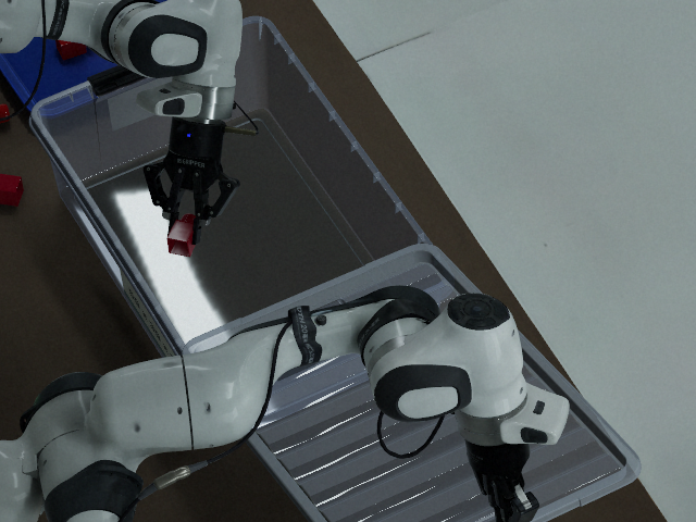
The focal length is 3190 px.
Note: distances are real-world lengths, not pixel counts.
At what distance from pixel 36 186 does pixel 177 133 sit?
34.5cm

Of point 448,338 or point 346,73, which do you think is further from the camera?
point 346,73

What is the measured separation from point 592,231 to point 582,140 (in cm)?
17.3

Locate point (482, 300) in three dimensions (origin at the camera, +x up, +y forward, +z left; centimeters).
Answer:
(-4.6, 366.3, -15.4)

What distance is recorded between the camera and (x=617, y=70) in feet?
15.668

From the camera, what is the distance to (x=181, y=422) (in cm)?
362.3

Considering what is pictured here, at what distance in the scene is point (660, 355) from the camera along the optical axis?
4.432 metres

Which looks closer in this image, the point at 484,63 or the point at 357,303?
the point at 357,303

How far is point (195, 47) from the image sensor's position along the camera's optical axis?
4329 mm

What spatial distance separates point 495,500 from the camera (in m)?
3.845

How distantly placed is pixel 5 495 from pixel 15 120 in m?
1.160

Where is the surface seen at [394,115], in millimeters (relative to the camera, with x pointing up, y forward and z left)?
(215, 4730, -68)

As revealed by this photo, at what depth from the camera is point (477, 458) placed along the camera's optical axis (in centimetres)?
375.6

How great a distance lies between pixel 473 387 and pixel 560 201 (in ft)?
3.239

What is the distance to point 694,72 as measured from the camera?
4768 mm

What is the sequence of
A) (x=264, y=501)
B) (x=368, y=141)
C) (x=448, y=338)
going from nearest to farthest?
(x=448, y=338)
(x=264, y=501)
(x=368, y=141)

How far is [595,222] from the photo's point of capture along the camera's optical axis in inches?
180.62
